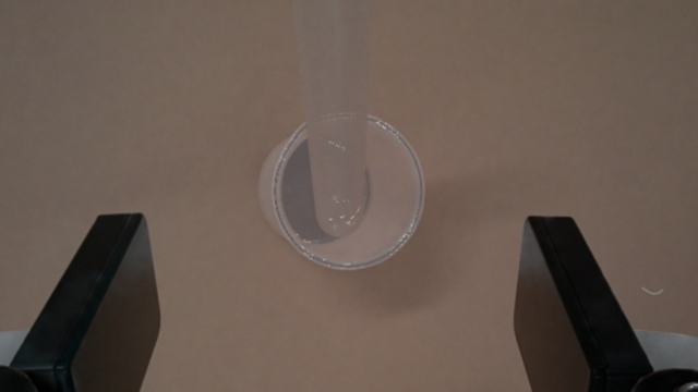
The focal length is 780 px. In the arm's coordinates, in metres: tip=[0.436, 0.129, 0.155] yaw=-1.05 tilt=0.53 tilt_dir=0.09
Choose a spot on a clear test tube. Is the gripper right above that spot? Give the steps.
Clear test tube: pixel (323, 62)
Where the gripper would land: (233, 212)
Gap right in the image ≈ 0.010 m
Gap up in the image ≈ 0.040 m
Image right, in the arm's axes = (cos(yaw), sin(yaw)) = (cos(-1.05), sin(-1.05)) = (0.498, -0.867)
Image up, in the arm's axes = (-sin(yaw), cos(yaw)) = (0.867, 0.498)
Move = gap right · image right + gap up · image up = 0.010 · (0.498, -0.867) + 0.040 · (0.867, 0.498) = (0.040, 0.011) m
New position = tip + move = (0.436, 0.129) + (0.040, 0.011) = (0.476, 0.140) m
Length of the move = √(0.040² + 0.011²) = 0.041 m
Lined up (within 0.02 m)? 0.041 ≥ 0.02, so no
